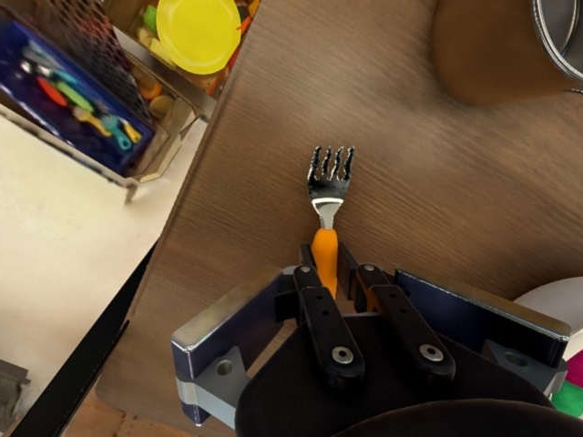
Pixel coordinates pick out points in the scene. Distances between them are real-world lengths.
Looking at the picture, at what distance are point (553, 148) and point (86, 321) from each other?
4.513 ft

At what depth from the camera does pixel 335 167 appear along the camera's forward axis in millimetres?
151

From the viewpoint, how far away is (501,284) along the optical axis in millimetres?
211

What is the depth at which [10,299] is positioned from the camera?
3.027 ft

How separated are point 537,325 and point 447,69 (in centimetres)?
13.8

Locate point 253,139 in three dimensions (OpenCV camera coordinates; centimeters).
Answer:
(-2.6, -5.3, 16.5)

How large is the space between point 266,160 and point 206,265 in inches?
3.64

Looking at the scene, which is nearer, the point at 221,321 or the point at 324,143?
the point at 221,321

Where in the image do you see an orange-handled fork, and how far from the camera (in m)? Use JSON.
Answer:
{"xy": [328, 195], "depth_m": 0.160}

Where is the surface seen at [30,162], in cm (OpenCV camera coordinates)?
(-87.3, -18.7, 78.2)

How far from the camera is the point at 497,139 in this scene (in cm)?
17.6

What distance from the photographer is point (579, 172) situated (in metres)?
0.19

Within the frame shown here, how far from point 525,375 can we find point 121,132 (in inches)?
28.89

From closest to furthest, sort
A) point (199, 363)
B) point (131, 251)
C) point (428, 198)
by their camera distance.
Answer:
point (199, 363), point (428, 198), point (131, 251)

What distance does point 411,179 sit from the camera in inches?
7.08

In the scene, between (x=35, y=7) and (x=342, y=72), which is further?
(x=35, y=7)

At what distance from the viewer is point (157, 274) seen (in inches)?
7.44

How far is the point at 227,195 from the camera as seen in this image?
174 mm
